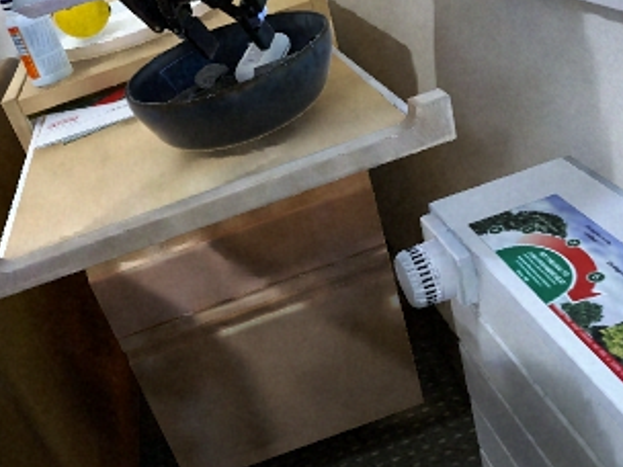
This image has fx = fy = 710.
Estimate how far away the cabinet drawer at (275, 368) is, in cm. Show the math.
Real span ~ 38.0 cm
Endpoints: (154, 412), (403, 323)
Apparent span = sqrt((403 - 154)**2 + (412 - 323)**2) = 264 px
Depth = focal length * real span / apparent span = 710 * 38.0 / 264 = 102.2 cm
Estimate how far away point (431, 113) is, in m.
0.528
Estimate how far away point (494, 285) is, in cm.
50.4
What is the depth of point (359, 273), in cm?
98.6
